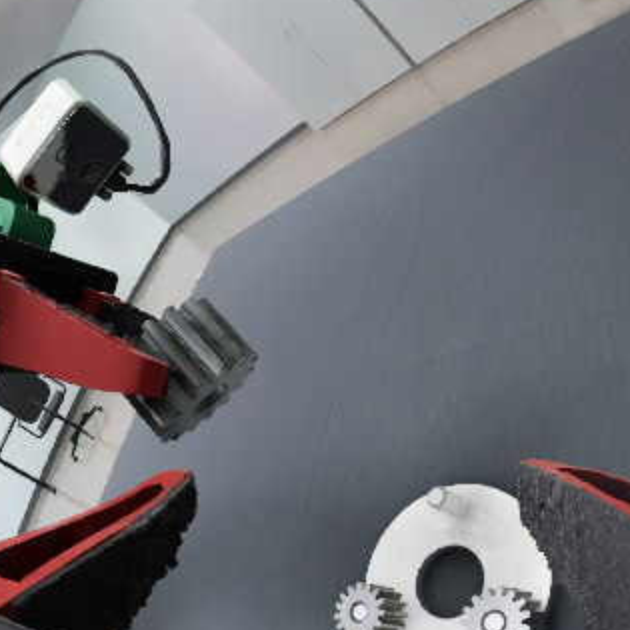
The metallic planetary gear at (195,349) has a depth from the camera of 13.1 centimeters.
From the lens, the spot at (357,307) is about 52.3 centimeters away.
Measured in 3D, the distance from the metallic planetary gear at (195,349) to the spot at (257,531) is 36.2 centimeters.
From the camera's viewpoint, the farther of the spot at (491,459) and the spot at (293,343) is the spot at (293,343).
The camera is separated from the spot at (239,329) by 72.4 centimeters.
Measured point to point, the spot at (357,307) and the spot at (239,329) are 26.3 centimeters apart.
The Euclidean distance from the spot at (207,467) to the spot at (563,617) measures 45.3 centimeters.
